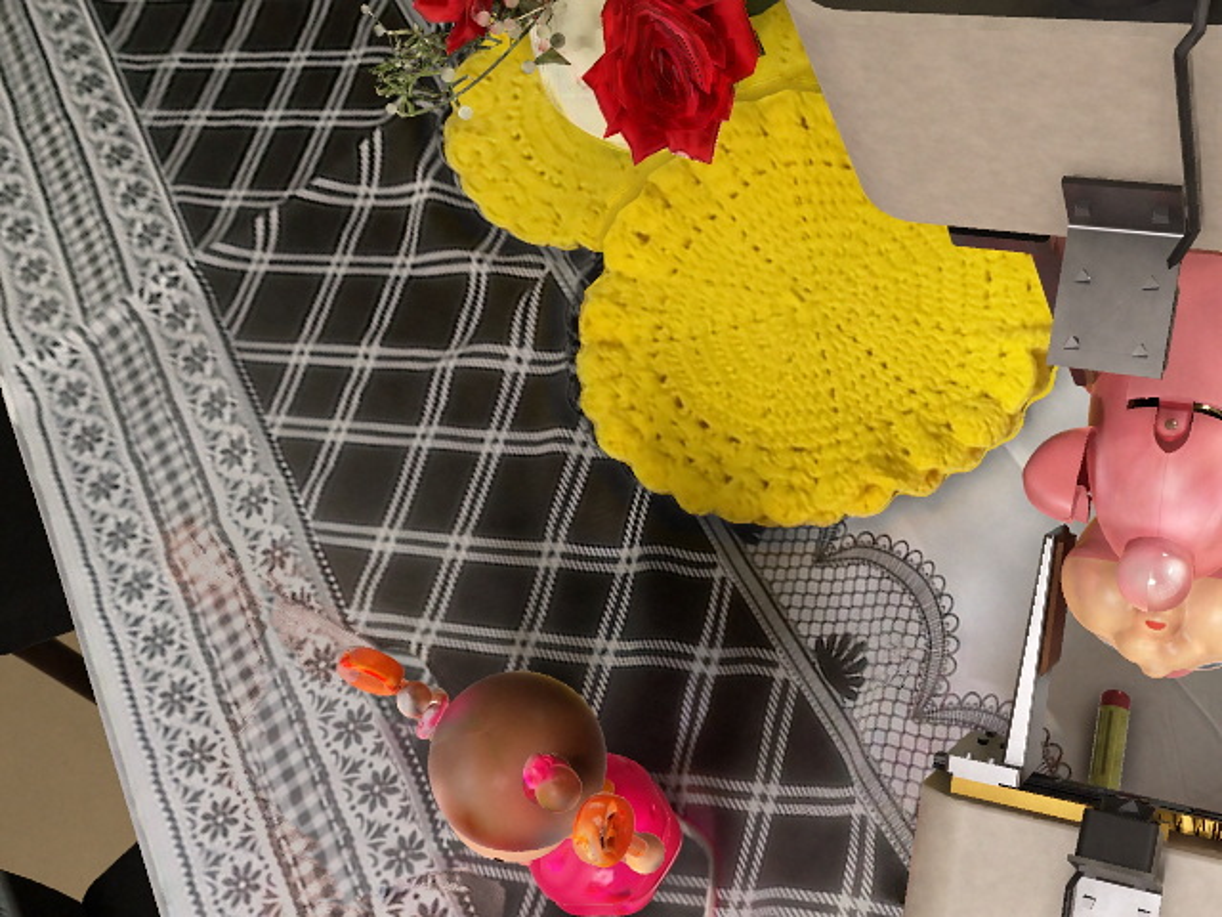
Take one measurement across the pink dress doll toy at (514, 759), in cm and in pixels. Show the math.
True size ~ 7.7 cm
Edge pixels: (446, 821), (582, 699)
Apparent size = sqrt((582 - 446)**2 + (821 - 699)**2) = 183 px
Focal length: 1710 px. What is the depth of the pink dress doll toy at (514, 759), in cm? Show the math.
Depth = focal length * true size / apparent size = 1710 * 7.7 / 183 = 72.0 cm
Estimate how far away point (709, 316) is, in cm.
96.5
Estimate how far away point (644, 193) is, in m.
1.01
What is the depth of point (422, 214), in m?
1.09
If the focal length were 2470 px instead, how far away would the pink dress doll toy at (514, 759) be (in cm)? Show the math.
Depth = focal length * true size / apparent size = 2470 * 7.7 / 183 = 103.9 cm
